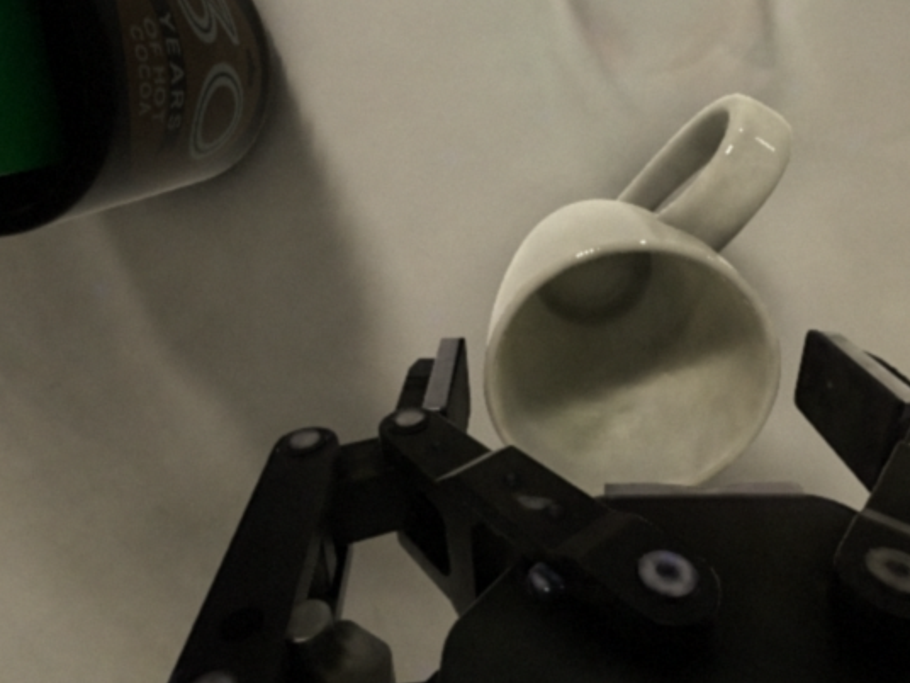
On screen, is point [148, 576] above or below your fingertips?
Below
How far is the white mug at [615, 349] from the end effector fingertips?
52 mm
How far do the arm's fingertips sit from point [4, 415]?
290 mm
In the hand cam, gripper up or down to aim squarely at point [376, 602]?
Down
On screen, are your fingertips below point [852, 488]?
No
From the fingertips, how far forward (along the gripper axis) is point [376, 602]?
75 mm
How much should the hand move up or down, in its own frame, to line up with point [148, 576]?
Down: 175 mm
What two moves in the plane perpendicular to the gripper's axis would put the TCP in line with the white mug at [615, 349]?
Right: 6 mm and down: 24 mm
